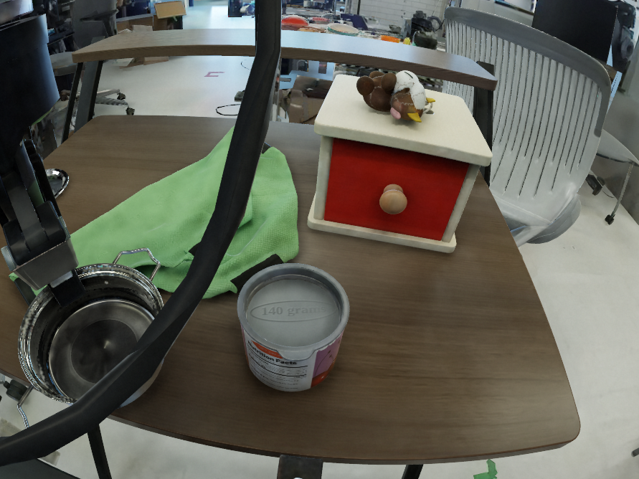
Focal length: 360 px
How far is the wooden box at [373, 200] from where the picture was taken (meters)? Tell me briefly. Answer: 0.314 metres or so.
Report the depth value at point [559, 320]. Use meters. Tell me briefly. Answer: It's roughly 1.150 metres from the lens.
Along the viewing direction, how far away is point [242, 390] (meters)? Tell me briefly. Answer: 0.218 metres, roughly.
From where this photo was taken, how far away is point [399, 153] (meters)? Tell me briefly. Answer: 0.279 metres.
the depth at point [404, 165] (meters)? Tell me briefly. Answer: Roughly 0.285 metres.
